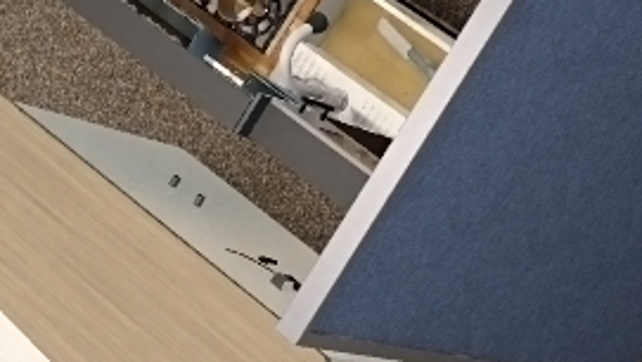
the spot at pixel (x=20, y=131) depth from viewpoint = 428 centimeters.
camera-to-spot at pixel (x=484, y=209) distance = 338 centimeters.
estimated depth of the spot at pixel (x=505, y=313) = 366 centimeters.
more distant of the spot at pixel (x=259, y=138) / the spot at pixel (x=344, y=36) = The spot at pixel (x=344, y=36).
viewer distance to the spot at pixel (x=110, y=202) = 415 centimeters.
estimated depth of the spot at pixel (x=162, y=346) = 405 centimeters.
